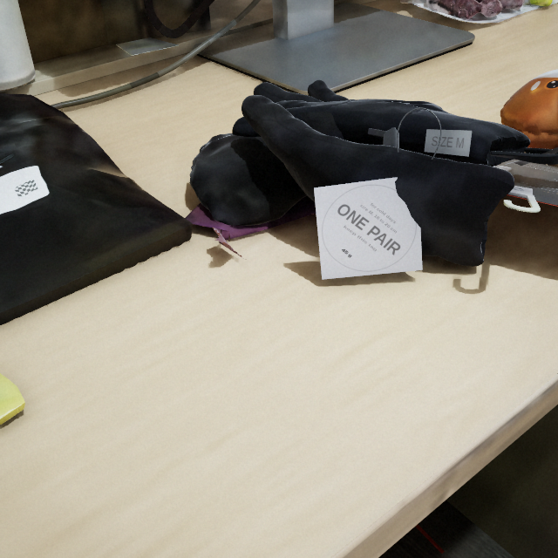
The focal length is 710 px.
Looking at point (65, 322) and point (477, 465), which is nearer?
point (477, 465)

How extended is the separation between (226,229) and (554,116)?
25.2cm

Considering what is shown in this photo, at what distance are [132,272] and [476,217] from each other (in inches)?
8.20

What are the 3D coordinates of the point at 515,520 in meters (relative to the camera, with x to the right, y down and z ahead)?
(0.357, 0.363, 1.074)

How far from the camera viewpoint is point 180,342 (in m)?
0.386

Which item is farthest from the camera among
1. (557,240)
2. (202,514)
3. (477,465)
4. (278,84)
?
(278,84)

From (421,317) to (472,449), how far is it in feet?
0.307

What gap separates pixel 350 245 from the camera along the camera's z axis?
410 mm

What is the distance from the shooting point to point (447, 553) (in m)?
1.122

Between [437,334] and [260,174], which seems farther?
[260,174]

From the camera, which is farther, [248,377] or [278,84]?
[278,84]

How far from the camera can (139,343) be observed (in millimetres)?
386

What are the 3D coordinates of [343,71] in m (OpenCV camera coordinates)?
(0.064, -0.204, 0.700)

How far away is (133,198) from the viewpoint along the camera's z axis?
0.476 m

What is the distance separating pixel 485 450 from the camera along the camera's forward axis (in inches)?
13.02

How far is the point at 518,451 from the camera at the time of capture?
1011 mm

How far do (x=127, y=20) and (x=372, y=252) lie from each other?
0.500 meters

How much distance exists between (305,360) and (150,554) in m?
0.128

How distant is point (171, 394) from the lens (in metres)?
0.353

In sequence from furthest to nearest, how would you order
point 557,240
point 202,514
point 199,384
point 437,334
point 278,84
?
point 278,84 > point 557,240 > point 437,334 > point 199,384 > point 202,514

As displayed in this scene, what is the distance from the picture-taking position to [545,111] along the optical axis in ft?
1.687

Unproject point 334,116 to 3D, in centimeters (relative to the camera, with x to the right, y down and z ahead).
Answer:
(3.7, -11.0, 48.0)

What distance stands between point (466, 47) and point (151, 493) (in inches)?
24.83
